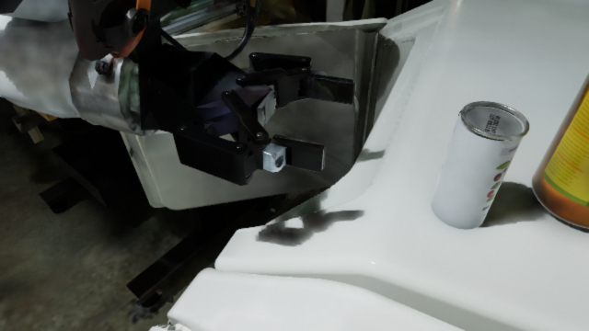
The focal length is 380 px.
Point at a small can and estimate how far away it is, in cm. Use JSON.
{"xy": [486, 159], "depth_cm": 24.0}
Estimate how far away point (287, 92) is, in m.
0.331
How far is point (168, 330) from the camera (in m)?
0.297
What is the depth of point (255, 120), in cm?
27.0
